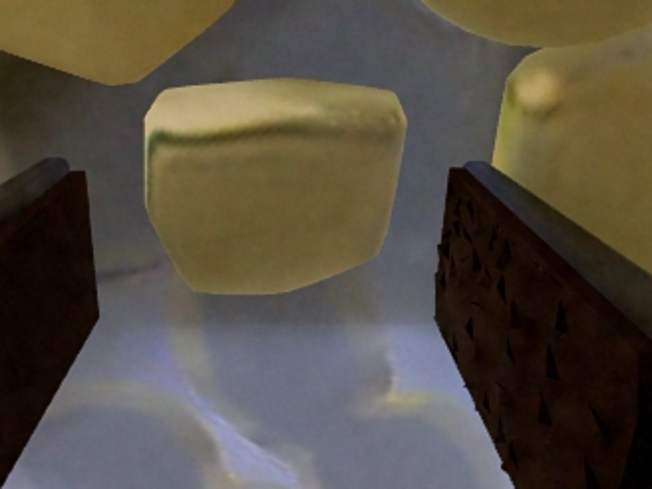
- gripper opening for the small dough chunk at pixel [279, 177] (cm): 3.4
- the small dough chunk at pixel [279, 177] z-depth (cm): 7.4
